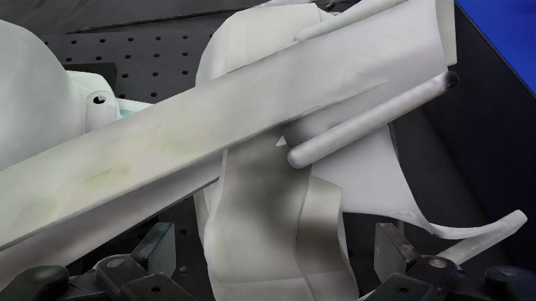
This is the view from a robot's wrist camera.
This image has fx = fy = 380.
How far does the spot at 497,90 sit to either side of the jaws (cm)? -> 14.4 cm right
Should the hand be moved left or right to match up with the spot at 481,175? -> right
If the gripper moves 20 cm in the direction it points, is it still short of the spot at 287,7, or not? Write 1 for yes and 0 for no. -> 0
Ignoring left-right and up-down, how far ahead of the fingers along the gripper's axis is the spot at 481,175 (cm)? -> about 9.5 cm
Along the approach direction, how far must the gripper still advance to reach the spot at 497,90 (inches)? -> about 3.2 in
